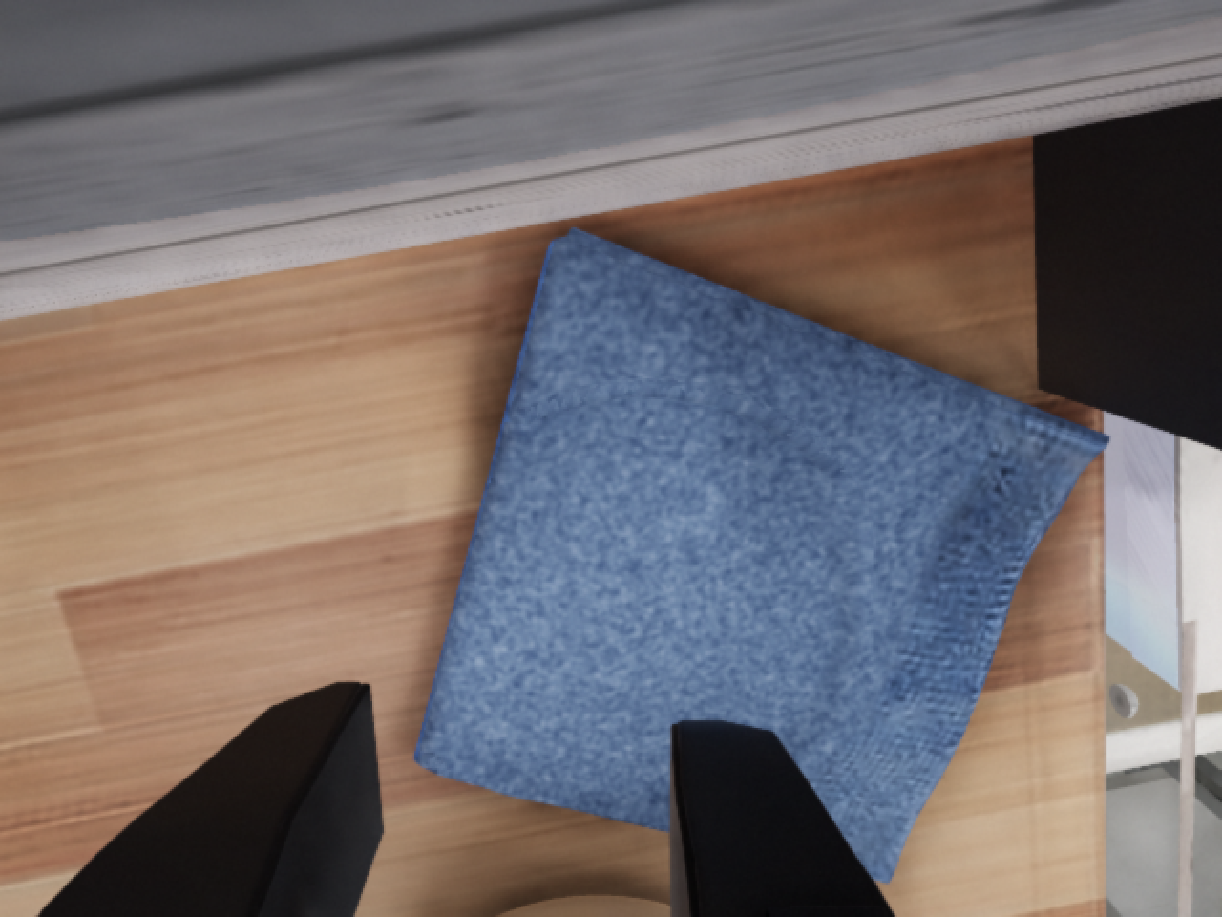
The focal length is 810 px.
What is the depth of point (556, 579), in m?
0.148
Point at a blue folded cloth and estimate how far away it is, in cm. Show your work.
Location: (883, 501)
Edges: (483, 492), (982, 686)
Size in the image = √((982 - 483)² + (686 - 492)²) = 535 px
Physical size ≈ 10.3 cm
Depth = focal length × physical size / size in the image = 810 × 10.3 / 535 = 15.6 cm
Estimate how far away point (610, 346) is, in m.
0.132
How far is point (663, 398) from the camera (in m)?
0.137
